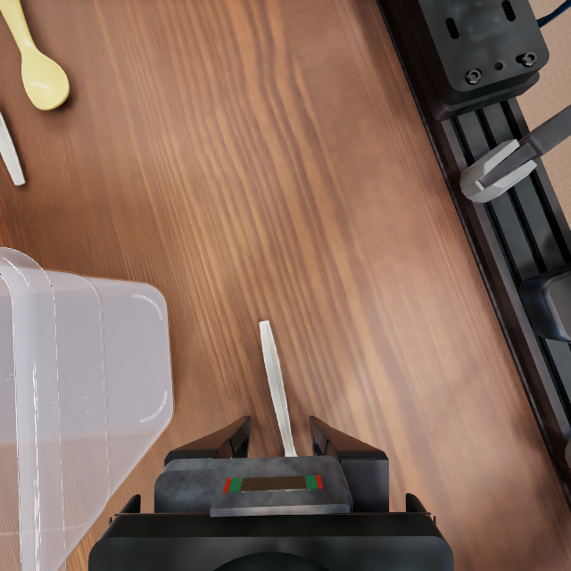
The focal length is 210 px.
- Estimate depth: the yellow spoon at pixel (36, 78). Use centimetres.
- Around 17.0 cm.
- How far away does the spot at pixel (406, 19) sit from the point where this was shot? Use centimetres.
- Around 15.4 cm.
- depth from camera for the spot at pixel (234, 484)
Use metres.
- Around 0.071 m.
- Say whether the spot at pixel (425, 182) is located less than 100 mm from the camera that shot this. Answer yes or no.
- No.
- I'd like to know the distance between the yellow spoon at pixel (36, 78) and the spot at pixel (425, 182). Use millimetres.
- Around 330 mm.
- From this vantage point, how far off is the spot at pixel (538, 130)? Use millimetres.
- Around 133 mm.
